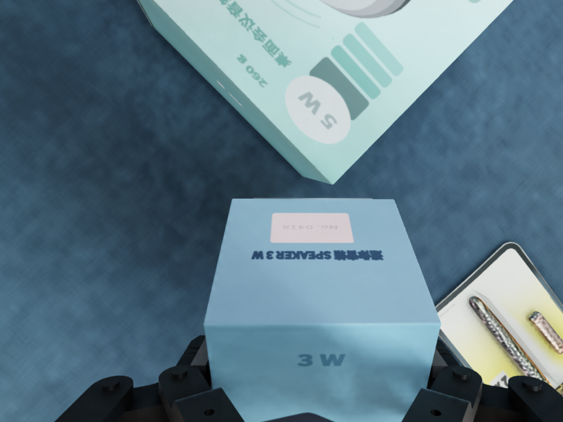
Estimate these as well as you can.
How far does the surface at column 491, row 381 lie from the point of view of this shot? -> 34.5 cm
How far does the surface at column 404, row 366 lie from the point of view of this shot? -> 12.9 cm
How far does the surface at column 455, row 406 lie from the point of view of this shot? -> 10.1 cm
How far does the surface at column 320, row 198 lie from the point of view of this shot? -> 17.8 cm
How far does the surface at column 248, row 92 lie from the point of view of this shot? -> 21.9 cm
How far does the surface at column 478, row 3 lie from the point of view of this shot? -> 22.8 cm
